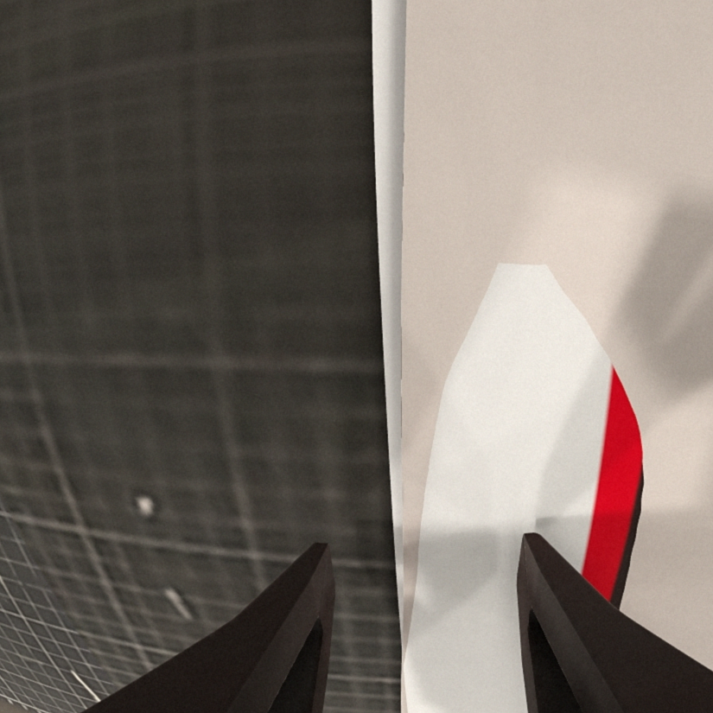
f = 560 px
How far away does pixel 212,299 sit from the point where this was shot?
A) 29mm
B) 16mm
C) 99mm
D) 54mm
C
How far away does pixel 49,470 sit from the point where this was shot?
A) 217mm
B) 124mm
B
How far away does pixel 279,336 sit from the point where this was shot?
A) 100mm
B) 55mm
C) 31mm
A
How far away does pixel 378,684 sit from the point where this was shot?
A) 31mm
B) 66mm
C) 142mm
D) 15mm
C
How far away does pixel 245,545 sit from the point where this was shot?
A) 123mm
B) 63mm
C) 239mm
A
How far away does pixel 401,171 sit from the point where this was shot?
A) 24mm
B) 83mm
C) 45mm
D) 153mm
B
